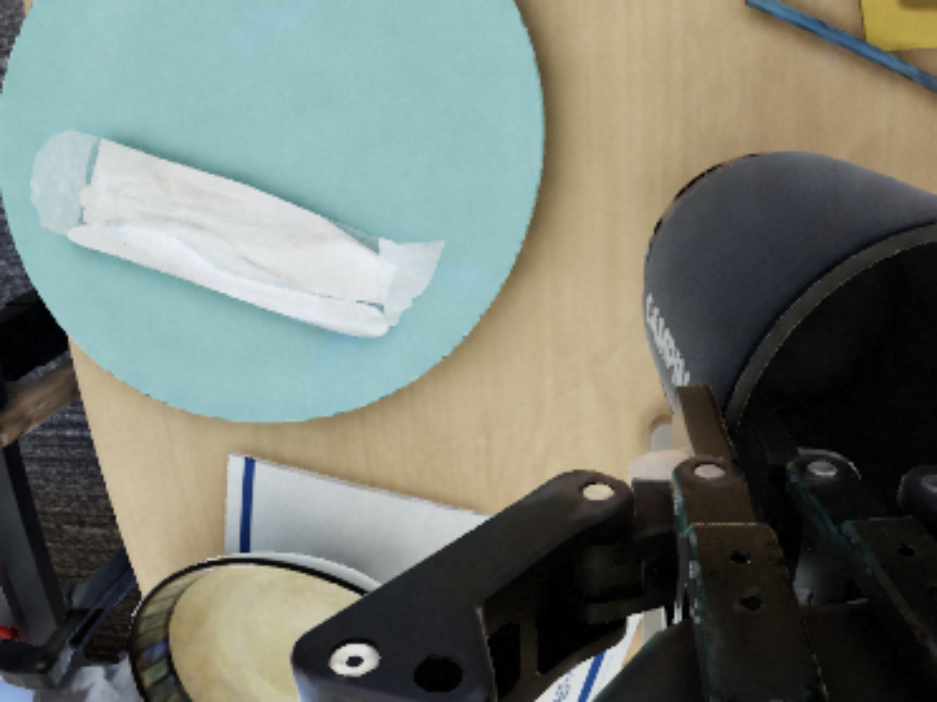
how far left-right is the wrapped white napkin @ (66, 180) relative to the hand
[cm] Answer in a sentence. Laterally, the wrapped white napkin @ (66, 180) lies away from the gripper tips by 27.3 centimetres to the left.
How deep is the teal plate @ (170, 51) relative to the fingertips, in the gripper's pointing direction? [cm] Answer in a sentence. The teal plate @ (170, 51) lies ahead of the gripper tips, along the gripper axis, by 19.0 centimetres.
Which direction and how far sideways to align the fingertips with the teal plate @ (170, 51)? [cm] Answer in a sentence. The lateral move that lines the hand up with the teal plate @ (170, 51) is 21.1 centimetres to the left.
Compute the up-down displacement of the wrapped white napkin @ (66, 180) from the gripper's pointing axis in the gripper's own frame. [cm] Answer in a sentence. The gripper's vertical error to the wrapped white napkin @ (66, 180), expressed in its own frame, is 4.3 centimetres up.
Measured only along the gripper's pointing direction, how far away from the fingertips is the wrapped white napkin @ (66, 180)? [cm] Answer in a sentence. Ignoring sideways offset, the wrapped white napkin @ (66, 180) is ahead of the fingertips along the approach axis by 18.3 centimetres.
